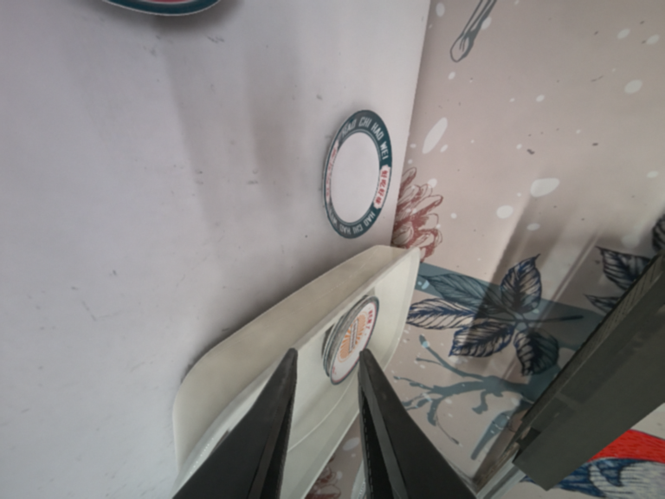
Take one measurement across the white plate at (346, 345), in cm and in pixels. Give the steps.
True size ≈ 17.5 cm
Edges: (331, 384), (373, 300)
Size in the image = √((373 - 331)² + (384 - 300)²) = 94 px
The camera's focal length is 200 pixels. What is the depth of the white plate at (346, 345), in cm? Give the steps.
Distance from the camera = focal length · true size / size in the image = 200 · 17.5 / 94 = 37.2 cm
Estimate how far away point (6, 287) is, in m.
0.11
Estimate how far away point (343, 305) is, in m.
0.22
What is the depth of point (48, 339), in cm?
12.2
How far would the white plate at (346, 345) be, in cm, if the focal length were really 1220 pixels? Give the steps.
Distance from the camera = focal length · true size / size in the image = 1220 · 17.5 / 94 = 227.1 cm
